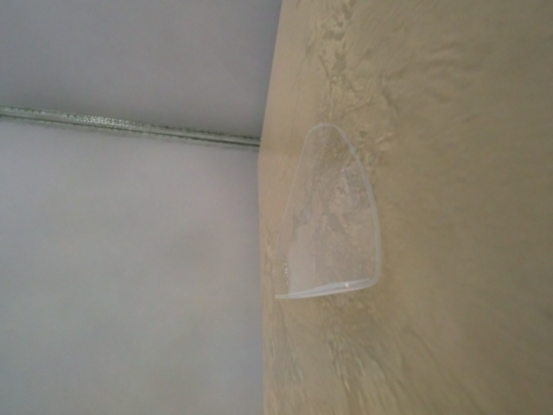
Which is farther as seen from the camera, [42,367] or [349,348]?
[42,367]

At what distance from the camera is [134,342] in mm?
313

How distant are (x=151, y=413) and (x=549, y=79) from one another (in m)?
0.41

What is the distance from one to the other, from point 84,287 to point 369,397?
1.394 ft

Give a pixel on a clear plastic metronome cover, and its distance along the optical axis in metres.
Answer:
(335, 206), 0.116 metres

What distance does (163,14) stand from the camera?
0.43 metres

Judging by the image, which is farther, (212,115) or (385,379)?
(212,115)

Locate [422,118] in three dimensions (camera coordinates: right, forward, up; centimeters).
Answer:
(4.5, 6.9, 2.7)

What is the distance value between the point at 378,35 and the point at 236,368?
389 mm

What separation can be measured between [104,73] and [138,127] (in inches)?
4.82

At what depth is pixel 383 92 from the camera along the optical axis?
0.290 ft

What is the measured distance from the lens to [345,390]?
0.334 feet

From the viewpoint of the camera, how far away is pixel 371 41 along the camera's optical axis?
99 mm

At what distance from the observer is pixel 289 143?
9.55 inches

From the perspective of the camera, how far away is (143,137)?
58.5cm

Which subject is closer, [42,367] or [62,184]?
[42,367]

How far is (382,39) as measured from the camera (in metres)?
0.09

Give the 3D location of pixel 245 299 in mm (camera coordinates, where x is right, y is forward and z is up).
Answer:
(-52, 381, -157)
